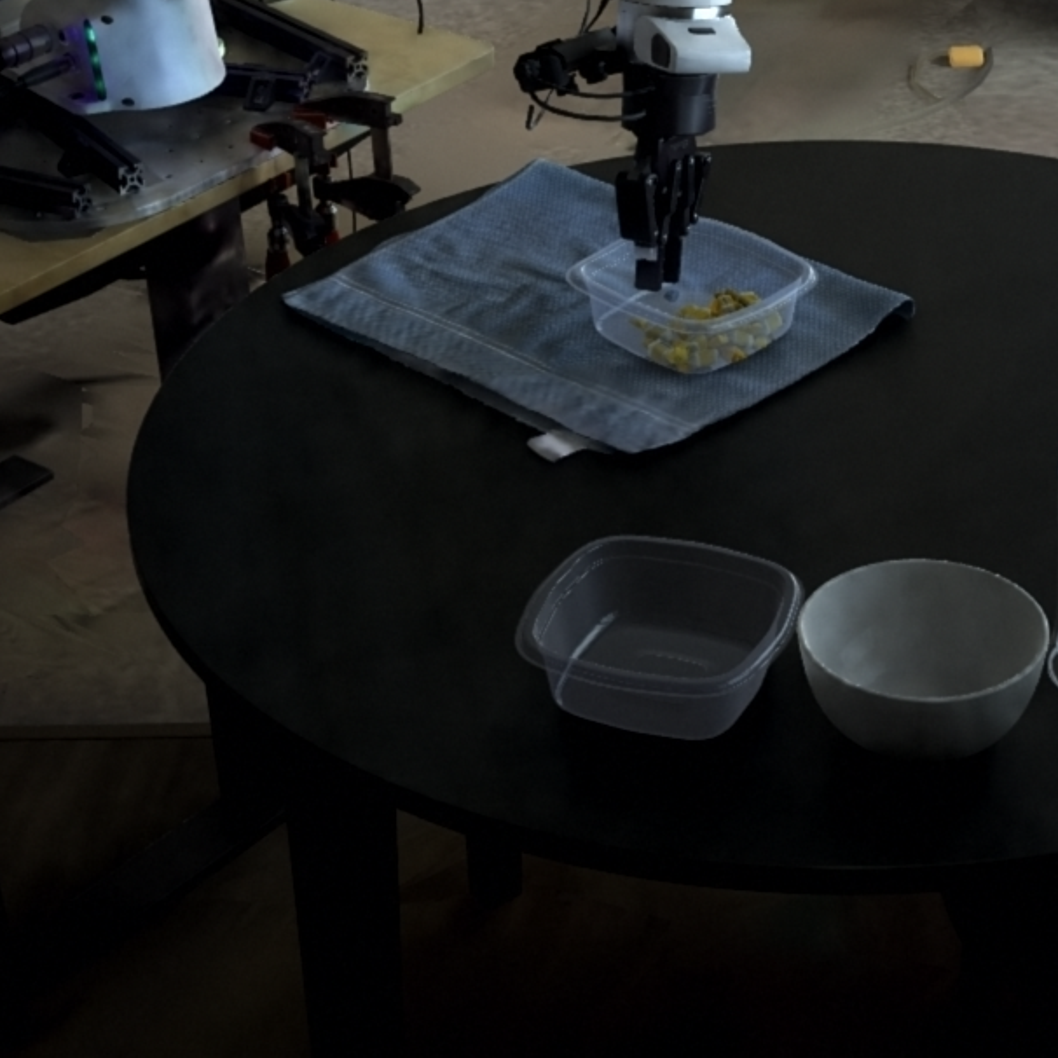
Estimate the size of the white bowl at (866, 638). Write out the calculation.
True size: about 14.9 cm
Edges: (803, 661), (1044, 661)
Size in the image = 1044 - 803 = 241 px
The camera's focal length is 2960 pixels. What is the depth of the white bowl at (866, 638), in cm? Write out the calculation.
Distance = focal length * true size / size in the image = 2960 * 14.9 / 241 = 183.0 cm
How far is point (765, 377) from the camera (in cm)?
233.6
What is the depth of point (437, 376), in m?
2.376
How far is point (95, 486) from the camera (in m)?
3.737
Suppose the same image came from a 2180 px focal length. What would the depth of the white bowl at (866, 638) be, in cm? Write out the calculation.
Distance = focal length * true size / size in the image = 2180 * 14.9 / 241 = 134.8 cm
